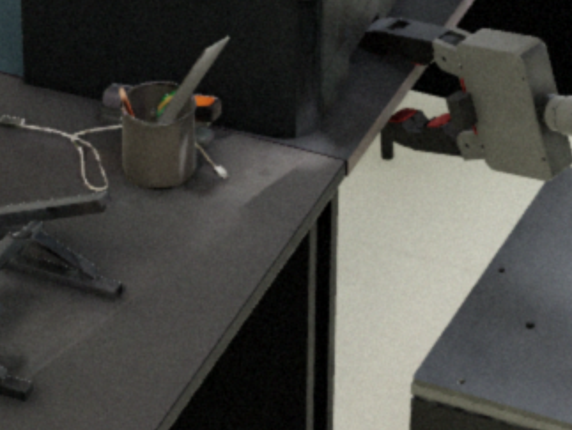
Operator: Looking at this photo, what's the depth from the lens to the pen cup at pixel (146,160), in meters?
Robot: 4.64 m
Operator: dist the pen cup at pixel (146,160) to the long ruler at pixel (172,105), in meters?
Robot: 0.10 m
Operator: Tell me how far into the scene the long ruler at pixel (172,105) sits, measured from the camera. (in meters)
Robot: 4.58 m
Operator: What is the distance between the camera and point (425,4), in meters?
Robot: 4.99 m
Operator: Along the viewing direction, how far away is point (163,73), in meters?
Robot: 4.76 m
